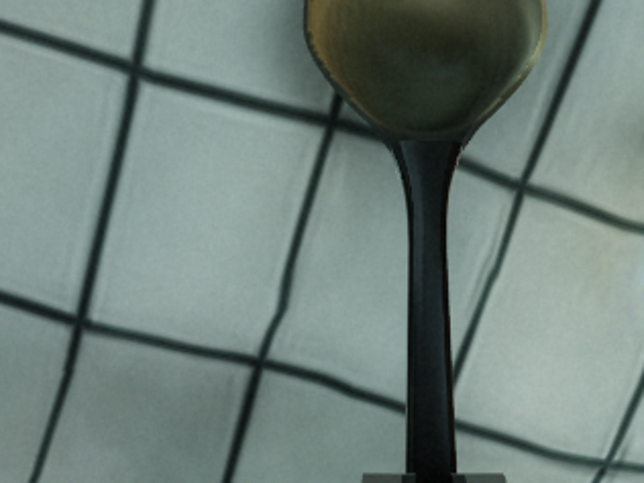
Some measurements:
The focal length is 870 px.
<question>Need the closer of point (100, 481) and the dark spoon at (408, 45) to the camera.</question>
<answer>dark spoon at (408, 45)</answer>
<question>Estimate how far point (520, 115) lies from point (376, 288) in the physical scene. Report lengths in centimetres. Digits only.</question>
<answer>4.1</answer>
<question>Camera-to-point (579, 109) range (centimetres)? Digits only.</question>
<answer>15.6</answer>
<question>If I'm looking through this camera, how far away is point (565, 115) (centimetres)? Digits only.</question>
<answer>15.6</answer>
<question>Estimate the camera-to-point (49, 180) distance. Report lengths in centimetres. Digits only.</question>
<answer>16.5</answer>
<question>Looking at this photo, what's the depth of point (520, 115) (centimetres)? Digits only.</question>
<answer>15.7</answer>
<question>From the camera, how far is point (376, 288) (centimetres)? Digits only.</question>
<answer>16.4</answer>
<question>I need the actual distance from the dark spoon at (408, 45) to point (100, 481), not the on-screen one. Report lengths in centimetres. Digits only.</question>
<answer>10.4</answer>
